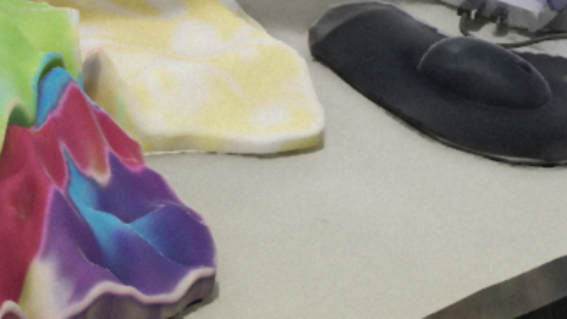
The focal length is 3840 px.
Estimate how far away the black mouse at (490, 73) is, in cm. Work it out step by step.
Actual size ≈ 9.0 cm
Edges: (425, 52), (550, 94)
Size in pixels = √((550 - 425)² + (94 - 52)²) = 132 px
Distance from the camera = focal length · actual size / size in pixels = 3840 · 9.0 / 132 = 261.8 cm
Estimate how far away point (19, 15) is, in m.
2.436
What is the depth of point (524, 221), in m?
2.479
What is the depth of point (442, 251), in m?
2.420
